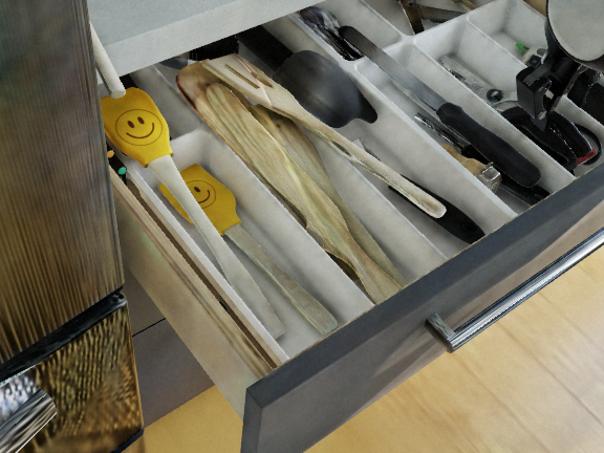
[INFO] d(the black handled knife at pixel [487, 146], the wooden utensil at pixel [253, 84]) (m): 0.259
[INFO] the wooden utensil at pixel [253, 84] depth estimate (m): 0.825
[INFO] the point at [182, 361] rearward offset from the wooden spatula at pixel [288, 174] (m): 0.477
[INFO] closer to camera (the point at [36, 385] vs the black utensil at pixel [314, 94]): point at [36, 385]
[INFO] the point at [238, 404] camera depth (m): 0.657
[INFO] distance camera to the yellow utensil at pixel [152, 147] (m): 0.763
[INFO] the black handled knife at pixel [487, 146] distance to camera (m): 0.834
